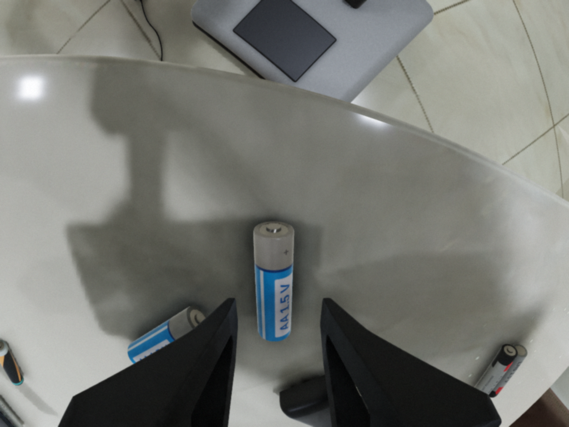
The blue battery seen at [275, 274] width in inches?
0.5 in
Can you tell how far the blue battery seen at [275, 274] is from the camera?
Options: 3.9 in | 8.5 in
3.9 in
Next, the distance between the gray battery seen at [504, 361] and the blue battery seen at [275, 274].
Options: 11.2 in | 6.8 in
6.8 in
